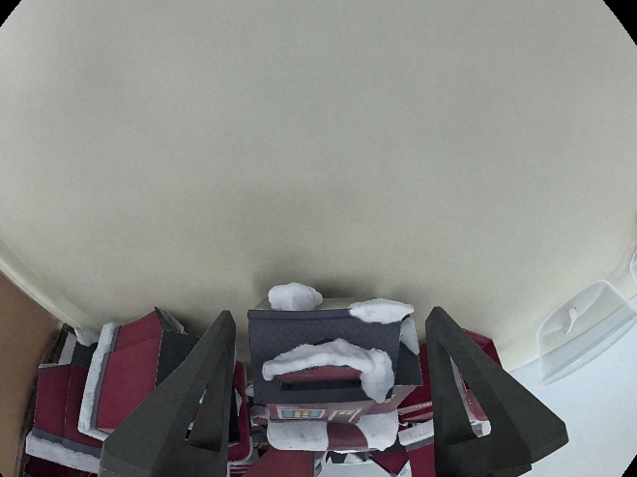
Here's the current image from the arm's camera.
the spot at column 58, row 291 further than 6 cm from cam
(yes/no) Yes.
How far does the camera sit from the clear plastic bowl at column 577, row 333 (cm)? 13.8
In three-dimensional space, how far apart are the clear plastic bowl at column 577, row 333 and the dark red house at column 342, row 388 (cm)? 21.7
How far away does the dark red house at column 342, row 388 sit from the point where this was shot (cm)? 9.8
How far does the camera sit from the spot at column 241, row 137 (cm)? 8.0
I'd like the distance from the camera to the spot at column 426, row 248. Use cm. 11.6
